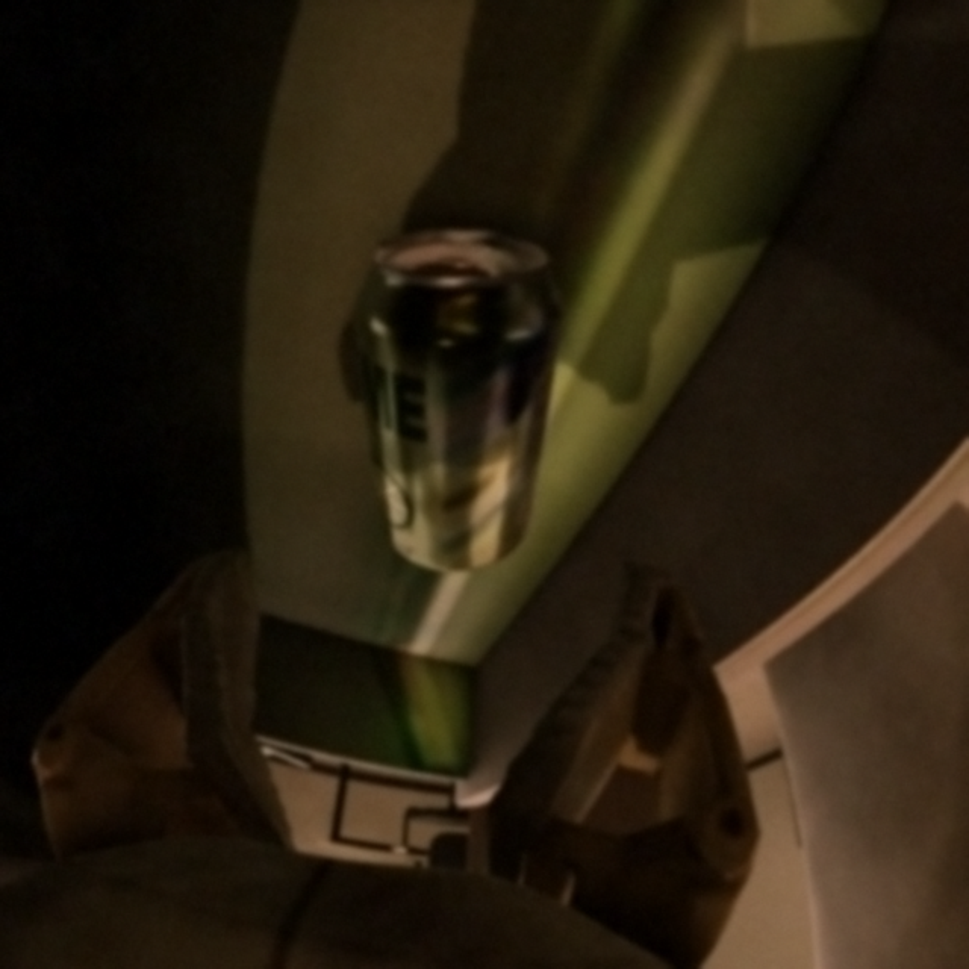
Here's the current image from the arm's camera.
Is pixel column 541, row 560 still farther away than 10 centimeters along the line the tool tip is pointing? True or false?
true
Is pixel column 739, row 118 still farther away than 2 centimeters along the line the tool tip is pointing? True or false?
true
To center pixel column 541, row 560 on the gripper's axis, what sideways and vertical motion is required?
right: 5.0 centimeters, down: 6.7 centimeters
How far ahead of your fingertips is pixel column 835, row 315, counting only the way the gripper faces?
around 0.6 centimeters
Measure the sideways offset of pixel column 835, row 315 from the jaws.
right: 12.2 centimeters
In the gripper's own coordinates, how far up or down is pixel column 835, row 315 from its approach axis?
up: 8.3 centimeters
